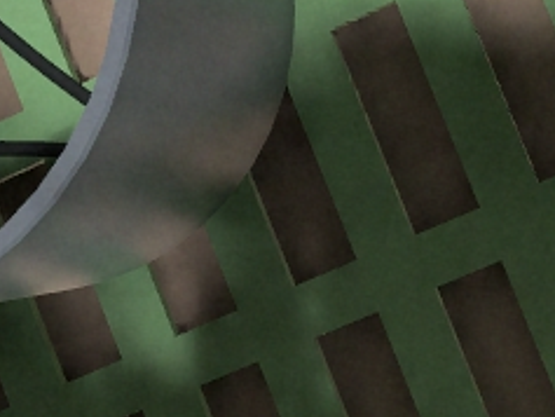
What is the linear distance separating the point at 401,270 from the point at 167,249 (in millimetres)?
30

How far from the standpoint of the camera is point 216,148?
193 millimetres

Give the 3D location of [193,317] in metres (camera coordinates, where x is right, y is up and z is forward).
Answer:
(-0.011, -0.014, 0.220)

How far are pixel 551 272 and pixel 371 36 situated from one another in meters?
0.038

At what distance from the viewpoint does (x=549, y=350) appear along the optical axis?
0.204 meters

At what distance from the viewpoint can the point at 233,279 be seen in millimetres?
214

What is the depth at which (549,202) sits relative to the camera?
204mm

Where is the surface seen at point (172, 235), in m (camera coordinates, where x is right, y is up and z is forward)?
(-0.013, -0.003, 0.206)

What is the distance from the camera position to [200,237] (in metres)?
0.219

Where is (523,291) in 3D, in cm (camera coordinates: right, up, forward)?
(3.0, -1.0, 20.5)

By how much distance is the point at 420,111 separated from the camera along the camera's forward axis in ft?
0.695

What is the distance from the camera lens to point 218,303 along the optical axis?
0.219 metres

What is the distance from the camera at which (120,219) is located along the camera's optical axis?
0.179 m

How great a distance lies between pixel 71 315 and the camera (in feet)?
0.734
